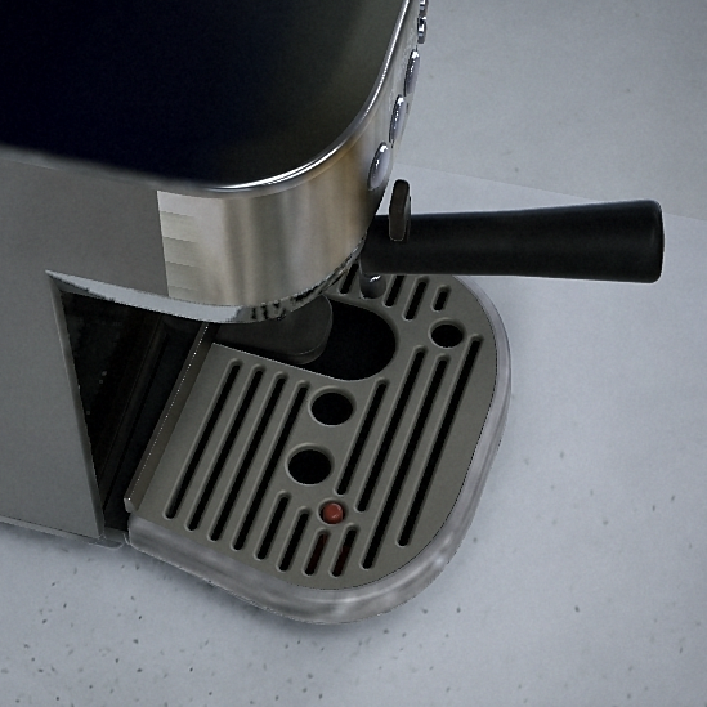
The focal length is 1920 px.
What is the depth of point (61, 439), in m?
0.779
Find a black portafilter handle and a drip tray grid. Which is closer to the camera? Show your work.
Black portafilter handle: at (605, 233), depth: about 70.3 cm
Drip tray grid: at (281, 482), depth: about 83.8 cm
Depths: 70.3 < 83.8
Closer to the camera: black portafilter handle
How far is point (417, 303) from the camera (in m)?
0.914
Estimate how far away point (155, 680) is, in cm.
84.0
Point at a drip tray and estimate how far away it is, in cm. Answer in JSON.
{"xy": [348, 608], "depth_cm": 81.0}
